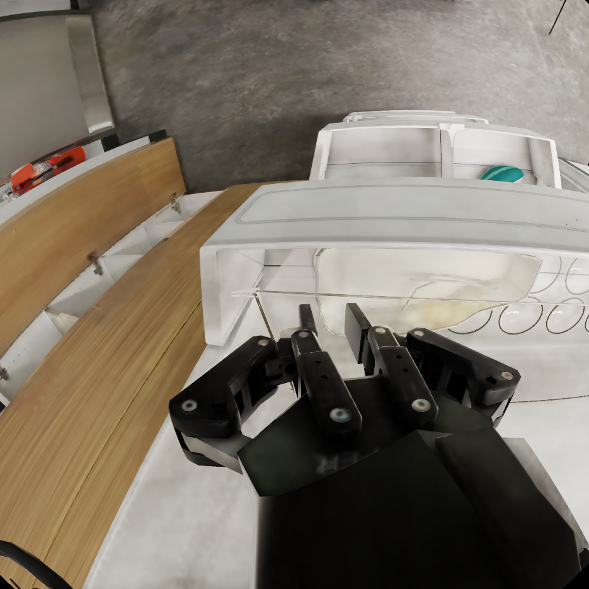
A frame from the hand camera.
The wooden cabinet door located at column 92, row 207: more than 200 cm from the lens or not? Yes or no? -> no
Going by depth from the camera, is the spot at column 353, row 101 the nearer one relative to the spot at column 467, row 373? Yes or no? -> no
Which of the spot at column 193, row 187 and the spot at column 279, row 397 is at the greater distance from the camera? -> the spot at column 193, row 187
Please report the distance between the lens and the spot at column 383, row 43. Round it. -> 83 cm
I need to know which of the spot at column 182, row 119 and the spot at column 373, row 41 is farther from the camera. -> the spot at column 182, row 119
